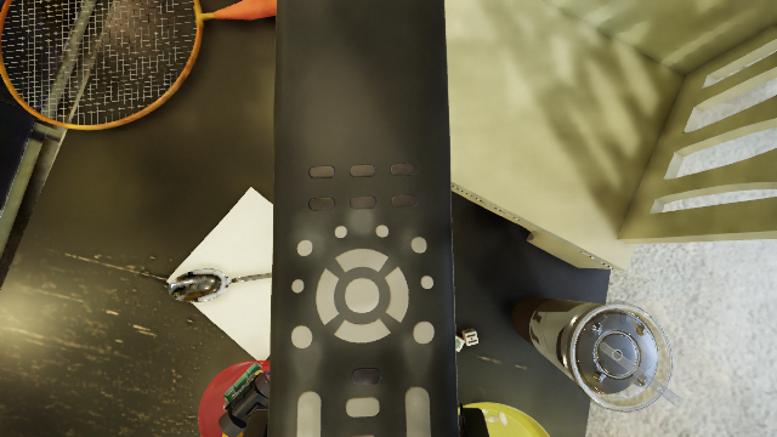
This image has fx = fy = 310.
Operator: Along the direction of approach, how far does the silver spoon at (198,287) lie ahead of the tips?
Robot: Approximately 25.8 cm.
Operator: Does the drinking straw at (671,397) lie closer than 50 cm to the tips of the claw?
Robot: yep
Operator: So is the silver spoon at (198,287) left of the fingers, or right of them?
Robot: Left, I think.
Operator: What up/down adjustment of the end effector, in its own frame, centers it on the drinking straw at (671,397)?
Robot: The gripper's vertical error to the drinking straw at (671,397), expressed in its own frame, is 10.4 cm down.
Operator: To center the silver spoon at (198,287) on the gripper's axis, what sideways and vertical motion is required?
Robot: The gripper should go 24.4 cm to the left and 15.9 cm down.
